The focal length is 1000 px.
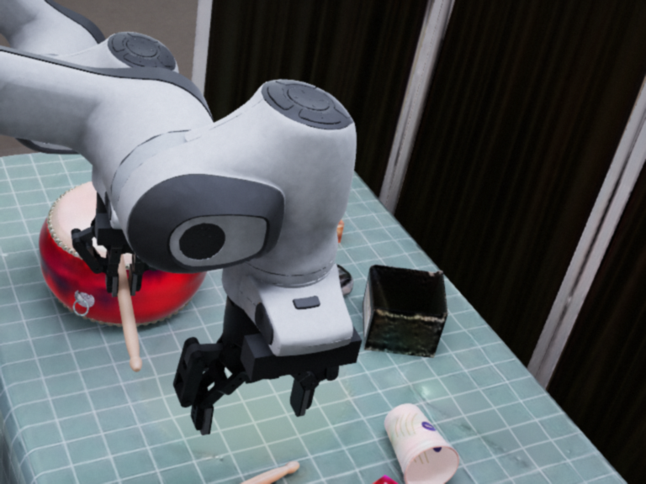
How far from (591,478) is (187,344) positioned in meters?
0.722

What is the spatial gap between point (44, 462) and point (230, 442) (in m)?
0.231

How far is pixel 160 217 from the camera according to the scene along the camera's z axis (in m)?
0.676

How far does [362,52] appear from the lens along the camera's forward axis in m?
2.090

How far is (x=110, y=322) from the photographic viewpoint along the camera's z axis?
1408 mm

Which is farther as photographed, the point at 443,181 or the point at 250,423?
the point at 443,181

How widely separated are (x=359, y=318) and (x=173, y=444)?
0.381 meters

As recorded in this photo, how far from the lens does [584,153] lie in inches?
72.27

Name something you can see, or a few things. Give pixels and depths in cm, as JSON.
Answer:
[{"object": "wooden drumstick", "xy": [123, 302], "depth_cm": 121.5}, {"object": "black open box", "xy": [417, 302], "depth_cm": 154.6}, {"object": "paper cup", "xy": [416, 465], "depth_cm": 130.2}]

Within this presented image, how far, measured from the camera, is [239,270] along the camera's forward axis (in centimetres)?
77.4

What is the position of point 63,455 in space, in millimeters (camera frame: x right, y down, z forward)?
(-319, 262, 1230)

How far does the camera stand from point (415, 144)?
2.192m

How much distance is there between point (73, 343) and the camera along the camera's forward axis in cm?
138.8

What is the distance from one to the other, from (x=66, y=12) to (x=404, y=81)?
1.126 meters

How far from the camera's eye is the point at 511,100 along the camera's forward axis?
1940 millimetres

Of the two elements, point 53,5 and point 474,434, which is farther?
point 474,434

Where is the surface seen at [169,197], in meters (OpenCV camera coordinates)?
(-0.103, -0.030, 0.673)

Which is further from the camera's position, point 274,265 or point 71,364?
point 71,364
